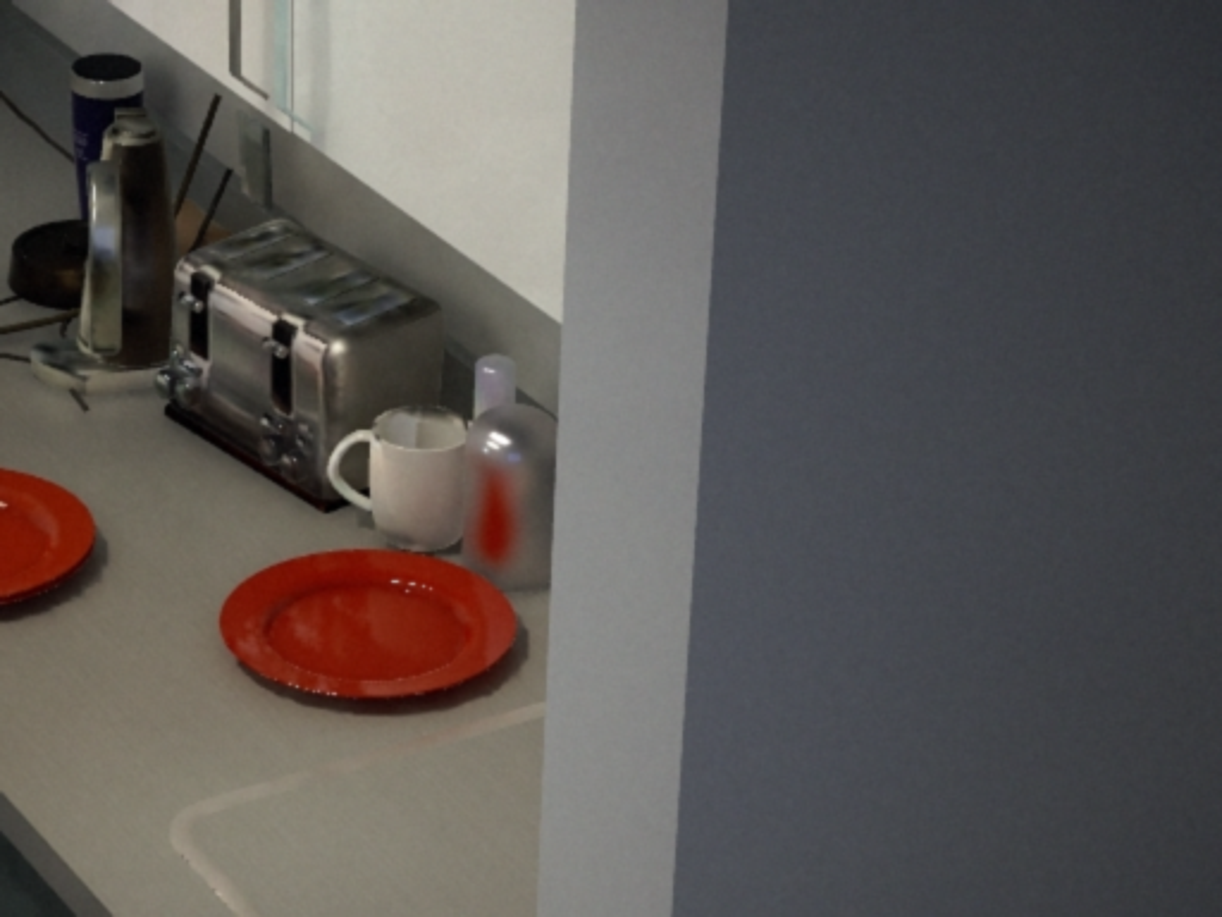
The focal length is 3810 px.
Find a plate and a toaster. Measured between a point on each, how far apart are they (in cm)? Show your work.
Plate: at (411, 641), depth ≈ 337.9 cm
Toaster: at (256, 354), depth ≈ 361.1 cm
Gap in the image plane ≈ 30.5 cm
Depth gap = 361.1 - 337.9 = 23.2 cm
Distance = sqrt(gap in the image plane^2 + depth gap^2) = sqrt(30.5^2 + 23.2^2) = 38.3 cm
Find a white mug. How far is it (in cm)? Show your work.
Position in the image: (409, 507)
Edge pixels: (391, 542), (403, 406)
Size in the image = sqrt((403 - 391)^2 + (542 - 406)^2) = 137 px
True size ≈ 12.8 cm
Distance = focal length * true size / size in the image = 3810 * 12.8 / 137 = 356.0 cm
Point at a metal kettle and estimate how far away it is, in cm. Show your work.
Position in the image: (115, 311)
Edge pixels: (123, 367), (138, 107)
Size in the image = sqrt((138 - 123)^2 + (367 - 107)^2) = 260 px
True size ≈ 25.9 cm
Distance = focal length * true size / size in the image = 3810 * 25.9 / 260 = 379.5 cm
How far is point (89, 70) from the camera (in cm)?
409.0
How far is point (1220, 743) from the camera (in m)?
1.99
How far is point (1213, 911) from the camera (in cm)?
204.9
